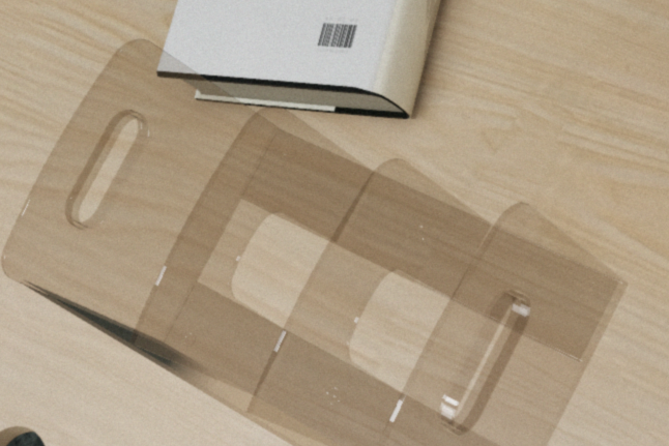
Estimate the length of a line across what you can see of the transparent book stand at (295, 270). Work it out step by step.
Physical size: about 28.2 cm
Edges: (52, 148), (566, 408)
Apparent size = sqrt((566 - 52)^2 + (408 - 148)^2) = 576 px
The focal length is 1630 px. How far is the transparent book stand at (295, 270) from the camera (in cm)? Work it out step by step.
Depth = focal length * physical size / apparent size = 1630 * 28.2 / 576 = 79.8 cm
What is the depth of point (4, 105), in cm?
105.3
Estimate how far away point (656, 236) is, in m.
0.802
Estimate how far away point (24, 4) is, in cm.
107.9
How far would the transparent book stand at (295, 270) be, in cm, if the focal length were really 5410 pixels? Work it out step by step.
Depth = focal length * physical size / apparent size = 5410 * 28.2 / 576 = 264.9 cm
